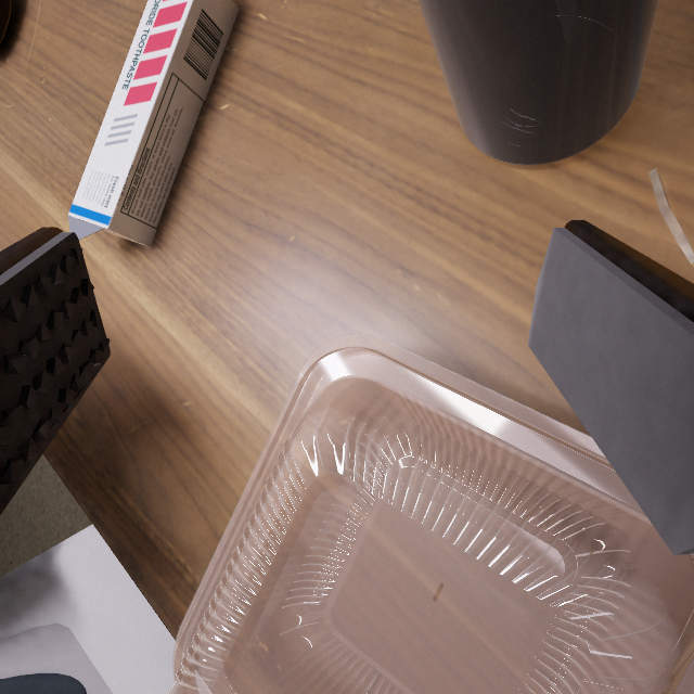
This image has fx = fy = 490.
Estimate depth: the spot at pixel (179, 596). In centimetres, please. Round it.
24 cm

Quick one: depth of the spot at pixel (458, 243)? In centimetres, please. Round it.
21 cm

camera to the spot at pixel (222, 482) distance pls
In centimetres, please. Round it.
24 cm

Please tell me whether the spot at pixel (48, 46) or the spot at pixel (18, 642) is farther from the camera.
the spot at pixel (18, 642)

